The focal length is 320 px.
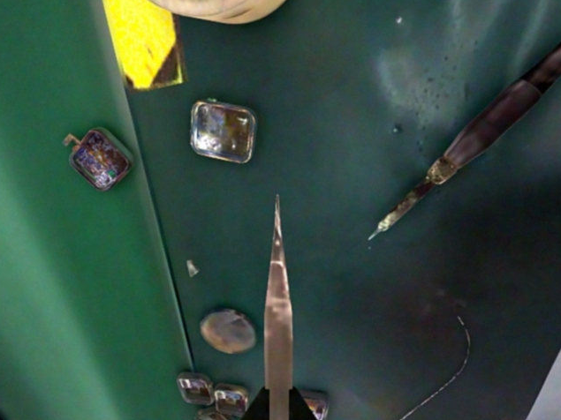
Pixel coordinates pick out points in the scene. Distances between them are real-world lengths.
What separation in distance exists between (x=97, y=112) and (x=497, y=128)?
0.26 meters

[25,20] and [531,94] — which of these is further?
[25,20]

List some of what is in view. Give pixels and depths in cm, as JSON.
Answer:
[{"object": "soldering iron", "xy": [513, 110], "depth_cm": 17.1}, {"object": "tweezers", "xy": [279, 356], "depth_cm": 12.3}, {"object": "small round disc", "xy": [236, 336], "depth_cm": 30.5}]

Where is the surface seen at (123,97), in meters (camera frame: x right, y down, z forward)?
(-0.110, -0.079, 0.222)

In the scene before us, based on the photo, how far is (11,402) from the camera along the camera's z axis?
1.499 ft

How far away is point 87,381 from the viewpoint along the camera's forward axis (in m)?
0.40

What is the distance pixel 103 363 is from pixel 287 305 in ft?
1.18

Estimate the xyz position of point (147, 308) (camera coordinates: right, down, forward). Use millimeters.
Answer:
(-134, 99, 319)

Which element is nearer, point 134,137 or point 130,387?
point 134,137

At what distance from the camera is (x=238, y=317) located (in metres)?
0.29

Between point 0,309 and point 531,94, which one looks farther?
point 0,309

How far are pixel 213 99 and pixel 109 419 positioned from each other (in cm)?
46.6

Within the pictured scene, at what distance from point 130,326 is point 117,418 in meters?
0.20

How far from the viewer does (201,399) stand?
14.23 inches

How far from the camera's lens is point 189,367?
352 millimetres

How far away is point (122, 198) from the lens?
26.2cm

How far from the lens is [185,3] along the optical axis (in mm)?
136

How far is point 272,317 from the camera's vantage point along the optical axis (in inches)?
4.75
